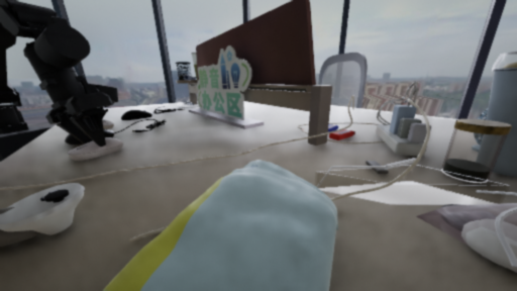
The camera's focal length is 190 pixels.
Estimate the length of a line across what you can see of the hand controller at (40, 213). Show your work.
Actual size ≈ 4.7 cm
Endpoints: (35, 193), (47, 234)
Size in pixels = √((47 − 35)² + (234 − 193)²) = 43 px
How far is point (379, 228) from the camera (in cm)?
20.2
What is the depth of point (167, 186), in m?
0.291
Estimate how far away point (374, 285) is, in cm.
14.7
